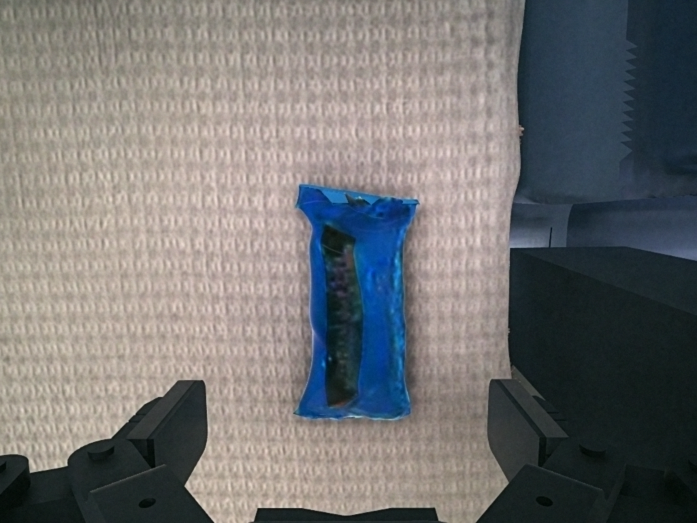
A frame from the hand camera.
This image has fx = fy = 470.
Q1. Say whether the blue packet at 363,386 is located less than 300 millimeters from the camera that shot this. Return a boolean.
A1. True

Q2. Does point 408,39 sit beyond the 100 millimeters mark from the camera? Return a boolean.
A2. True

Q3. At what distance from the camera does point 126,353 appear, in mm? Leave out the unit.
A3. 258

